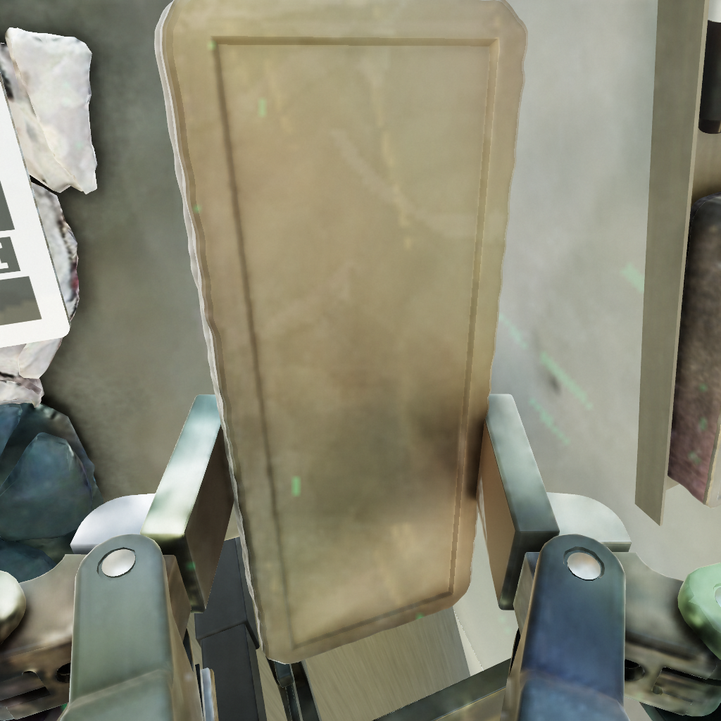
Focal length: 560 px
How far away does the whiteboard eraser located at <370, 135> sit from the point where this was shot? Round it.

~8 cm

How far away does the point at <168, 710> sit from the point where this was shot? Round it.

~6 cm

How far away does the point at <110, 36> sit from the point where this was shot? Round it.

~24 cm

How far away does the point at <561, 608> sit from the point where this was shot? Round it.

~8 cm

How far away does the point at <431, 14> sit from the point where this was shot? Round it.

~7 cm

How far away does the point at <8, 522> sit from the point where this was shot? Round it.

~29 cm

